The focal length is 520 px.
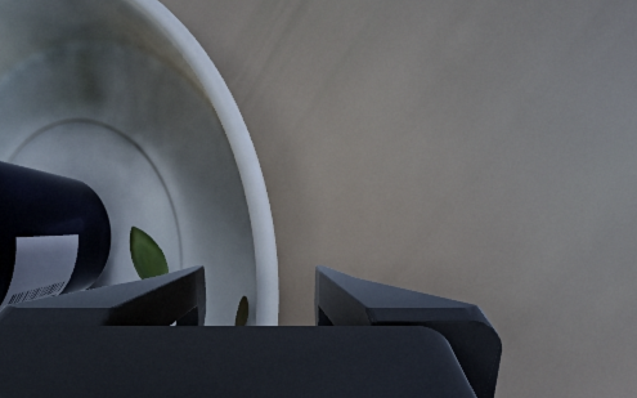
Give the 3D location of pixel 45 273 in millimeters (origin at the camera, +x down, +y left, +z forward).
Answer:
(34, 123, 227)

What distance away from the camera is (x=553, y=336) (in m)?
0.196

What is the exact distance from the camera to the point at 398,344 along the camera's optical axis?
2.88 inches

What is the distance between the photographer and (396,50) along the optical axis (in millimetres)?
219

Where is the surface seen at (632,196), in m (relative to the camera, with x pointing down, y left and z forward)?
(-0.001, -0.107, 0.187)

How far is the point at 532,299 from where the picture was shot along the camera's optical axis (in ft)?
0.652

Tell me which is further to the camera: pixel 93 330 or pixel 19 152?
pixel 19 152

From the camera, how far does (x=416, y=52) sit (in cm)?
21.6

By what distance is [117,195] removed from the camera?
270 millimetres

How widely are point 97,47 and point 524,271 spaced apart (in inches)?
9.21

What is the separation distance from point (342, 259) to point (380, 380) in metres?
0.160

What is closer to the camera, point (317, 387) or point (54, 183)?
point (317, 387)

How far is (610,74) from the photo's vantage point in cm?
19.0

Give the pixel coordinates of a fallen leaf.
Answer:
(140, 245)

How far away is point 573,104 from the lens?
7.65 inches

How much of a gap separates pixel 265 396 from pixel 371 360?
1.5cm

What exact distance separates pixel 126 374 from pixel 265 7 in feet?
0.678

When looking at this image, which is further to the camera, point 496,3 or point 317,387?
point 496,3
